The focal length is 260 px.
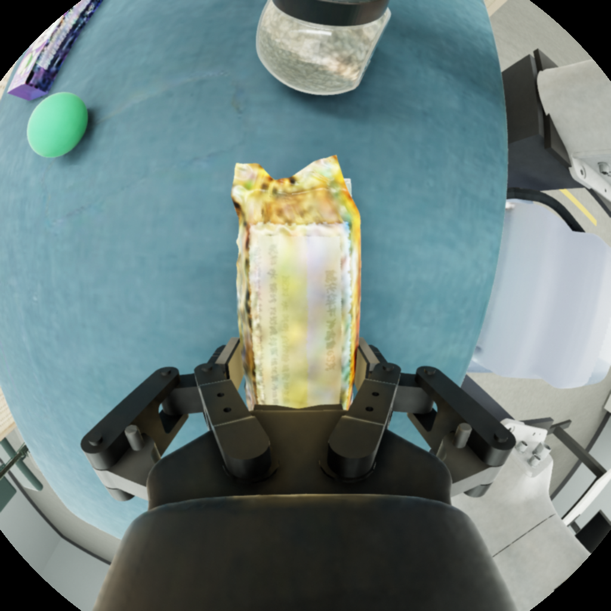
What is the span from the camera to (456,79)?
0.485 ft

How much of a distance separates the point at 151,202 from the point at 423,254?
0.222m

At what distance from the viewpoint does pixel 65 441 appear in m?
0.243

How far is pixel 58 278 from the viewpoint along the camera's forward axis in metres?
0.184

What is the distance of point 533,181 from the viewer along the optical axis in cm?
26.4

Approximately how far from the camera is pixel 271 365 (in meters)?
0.125

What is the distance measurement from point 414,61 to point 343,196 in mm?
187

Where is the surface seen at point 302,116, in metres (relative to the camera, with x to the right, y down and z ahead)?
(-0.002, -0.143, 0.162)

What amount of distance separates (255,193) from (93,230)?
18.1cm

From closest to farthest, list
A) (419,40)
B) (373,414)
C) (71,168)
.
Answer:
(373,414), (419,40), (71,168)

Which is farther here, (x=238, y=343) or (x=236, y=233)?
(x=236, y=233)

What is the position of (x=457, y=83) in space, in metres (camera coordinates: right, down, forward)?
(0.141, -0.206, 0.149)

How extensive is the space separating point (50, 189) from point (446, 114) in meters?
0.390

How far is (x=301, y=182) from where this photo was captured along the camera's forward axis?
114 mm

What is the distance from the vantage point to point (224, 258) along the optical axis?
0.617 feet

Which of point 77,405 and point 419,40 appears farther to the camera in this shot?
point 77,405

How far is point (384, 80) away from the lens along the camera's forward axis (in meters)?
0.152
